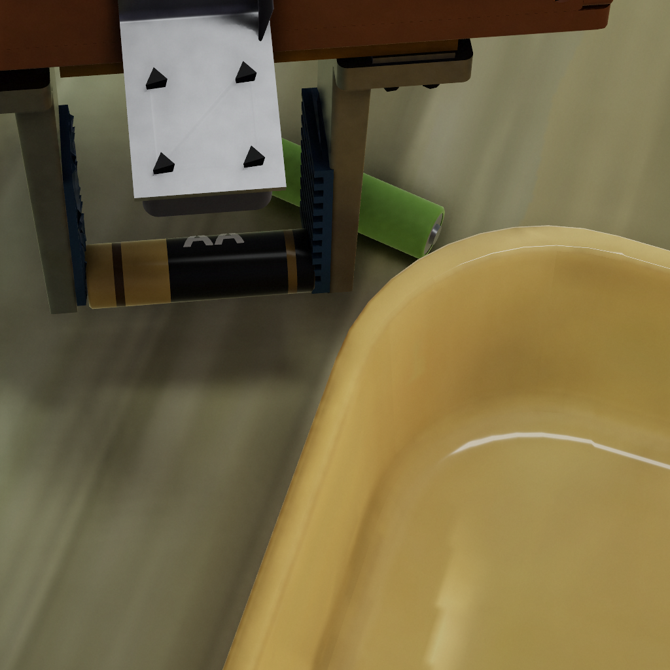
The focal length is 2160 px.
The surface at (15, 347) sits 20 in from the camera.
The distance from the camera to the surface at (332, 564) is 18 in.
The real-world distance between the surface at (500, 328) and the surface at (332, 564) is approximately 3 in.
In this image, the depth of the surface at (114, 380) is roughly 20 in.
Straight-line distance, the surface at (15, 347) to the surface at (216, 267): 3 in.
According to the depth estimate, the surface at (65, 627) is 19 in from the camera.
